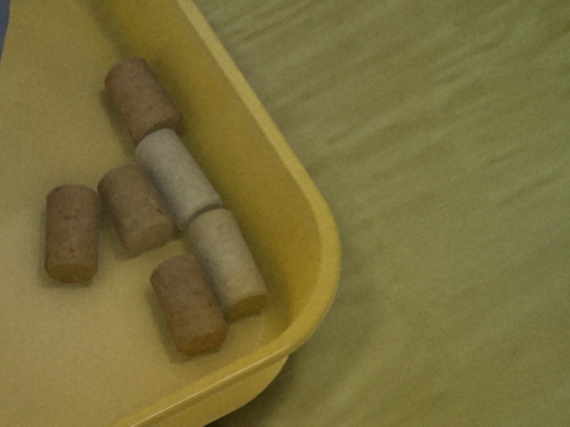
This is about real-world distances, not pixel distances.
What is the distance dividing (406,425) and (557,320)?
0.076 metres

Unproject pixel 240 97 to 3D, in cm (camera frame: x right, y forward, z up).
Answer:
(-1.7, 102.1, 4.4)

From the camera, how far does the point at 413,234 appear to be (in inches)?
42.23

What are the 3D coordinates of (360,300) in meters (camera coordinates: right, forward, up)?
(0.029, 1.057, -0.034)

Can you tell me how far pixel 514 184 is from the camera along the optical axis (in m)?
1.086

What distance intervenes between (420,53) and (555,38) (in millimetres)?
57

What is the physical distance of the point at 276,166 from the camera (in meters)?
1.016

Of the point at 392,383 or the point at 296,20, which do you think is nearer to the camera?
the point at 392,383

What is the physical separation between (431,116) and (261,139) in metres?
0.106

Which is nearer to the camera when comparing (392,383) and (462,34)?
(392,383)

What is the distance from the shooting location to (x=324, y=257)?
3.251ft

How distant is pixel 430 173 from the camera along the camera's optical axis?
3.563ft

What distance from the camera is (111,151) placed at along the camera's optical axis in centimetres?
107.8

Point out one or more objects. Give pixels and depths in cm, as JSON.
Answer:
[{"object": "brown cork", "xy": [68, 212], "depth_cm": 104.0}]

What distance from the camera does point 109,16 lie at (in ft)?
3.619

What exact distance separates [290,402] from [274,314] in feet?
0.117

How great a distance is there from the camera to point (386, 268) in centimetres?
106.5
